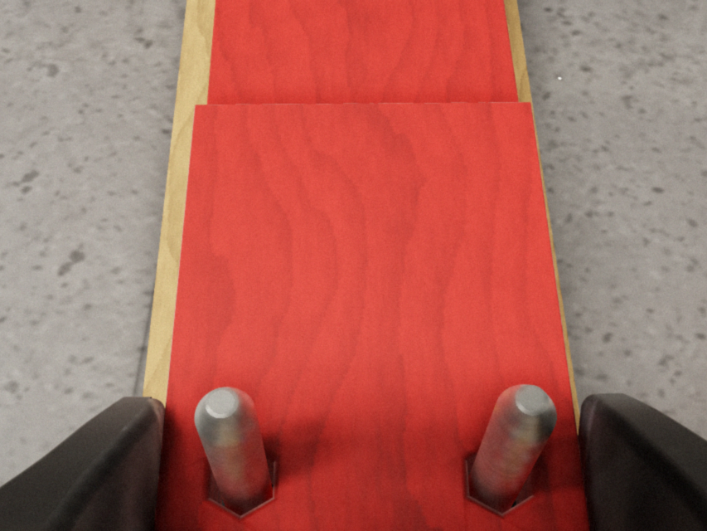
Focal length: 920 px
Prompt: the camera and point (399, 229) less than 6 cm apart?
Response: Nope

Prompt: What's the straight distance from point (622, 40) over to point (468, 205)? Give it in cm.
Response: 12.1 cm

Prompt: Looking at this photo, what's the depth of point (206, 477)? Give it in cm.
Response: 12.1 cm

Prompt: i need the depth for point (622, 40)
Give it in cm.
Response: 24.0 cm

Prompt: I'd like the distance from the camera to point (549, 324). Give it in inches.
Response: 5.2 in

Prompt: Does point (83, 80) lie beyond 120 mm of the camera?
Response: Yep

